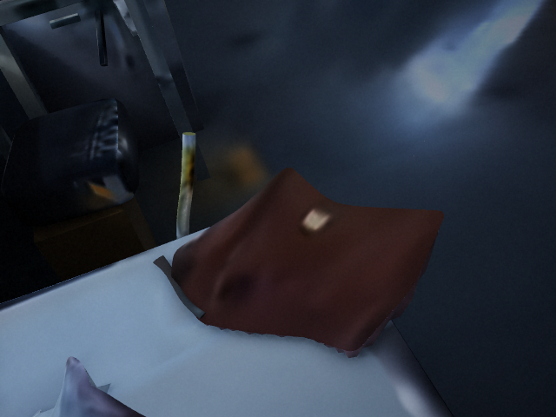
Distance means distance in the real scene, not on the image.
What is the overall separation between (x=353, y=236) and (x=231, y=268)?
0.580 ft

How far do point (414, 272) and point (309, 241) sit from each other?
14.1cm

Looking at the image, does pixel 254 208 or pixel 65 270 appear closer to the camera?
pixel 254 208

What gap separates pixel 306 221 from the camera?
0.701 m

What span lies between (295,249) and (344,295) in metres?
0.089

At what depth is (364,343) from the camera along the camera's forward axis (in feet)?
2.051

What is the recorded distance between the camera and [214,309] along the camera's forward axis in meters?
0.711

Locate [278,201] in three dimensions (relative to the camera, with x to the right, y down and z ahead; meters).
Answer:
(0.001, -0.009, 0.747)

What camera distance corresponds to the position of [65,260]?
1.379 m

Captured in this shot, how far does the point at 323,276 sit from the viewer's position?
2.225 feet

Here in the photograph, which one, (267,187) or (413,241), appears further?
(267,187)

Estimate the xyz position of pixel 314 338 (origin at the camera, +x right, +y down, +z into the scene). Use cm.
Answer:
(4.7, 16.7, 66.1)

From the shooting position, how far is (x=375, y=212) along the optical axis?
69.7 cm

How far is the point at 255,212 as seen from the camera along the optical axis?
762 millimetres

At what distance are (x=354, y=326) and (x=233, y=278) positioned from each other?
184 mm

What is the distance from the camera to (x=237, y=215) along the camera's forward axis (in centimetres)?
78.2
